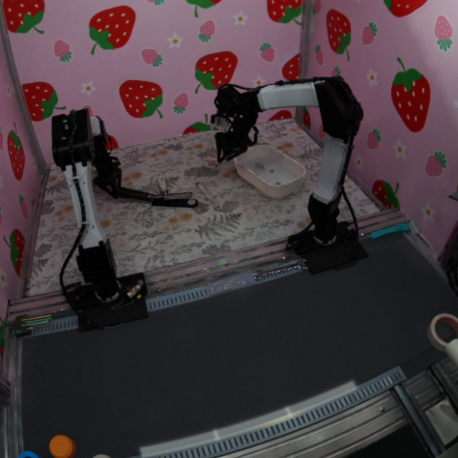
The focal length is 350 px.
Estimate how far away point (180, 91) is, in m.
1.381
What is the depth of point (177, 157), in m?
1.332
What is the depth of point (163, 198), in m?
1.096
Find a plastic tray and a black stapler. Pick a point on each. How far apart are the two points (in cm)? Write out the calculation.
Plastic tray: at (266, 157), depth: about 129.4 cm
Black stapler: at (155, 201), depth: about 110.5 cm
Gap in the image plane: about 40.8 cm
Depth gap = 129.4 - 110.5 = 18.9 cm
Total distance = sqrt(gap in the image plane^2 + depth gap^2) = sqrt(40.8^2 + 18.9^2) = 45.0 cm
